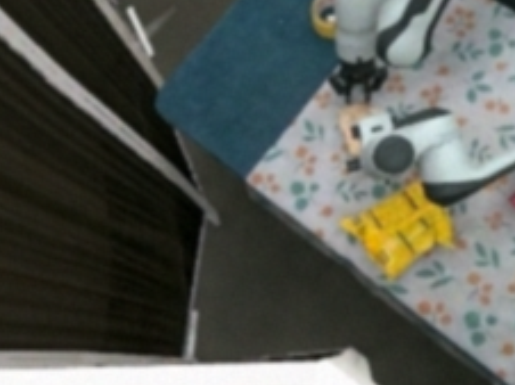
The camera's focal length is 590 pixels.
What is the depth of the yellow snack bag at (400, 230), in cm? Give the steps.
Physical size ≈ 14.1 cm
Opposite edges: (385, 200), (414, 257)
Size in the image = √((414 - 385)² + (257 - 200)²) = 64 px
Depth = focal length · physical size / size in the image = 590 · 14.1 / 64 = 130.0 cm
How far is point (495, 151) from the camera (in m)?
1.323
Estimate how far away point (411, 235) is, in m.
1.247
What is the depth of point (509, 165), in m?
1.017
